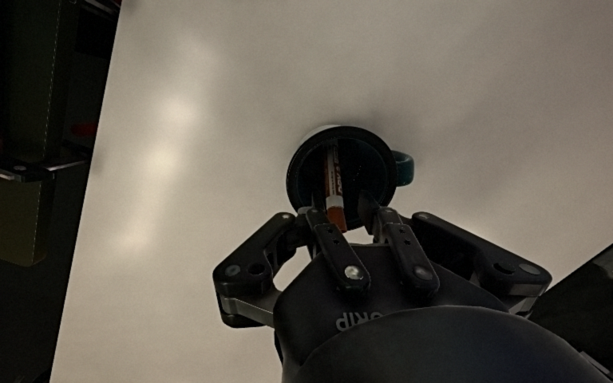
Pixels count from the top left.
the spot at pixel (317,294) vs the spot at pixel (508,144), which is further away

The spot at pixel (508,144).

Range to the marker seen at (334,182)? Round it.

About 8 inches.

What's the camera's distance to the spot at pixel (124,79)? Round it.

About 9 inches.

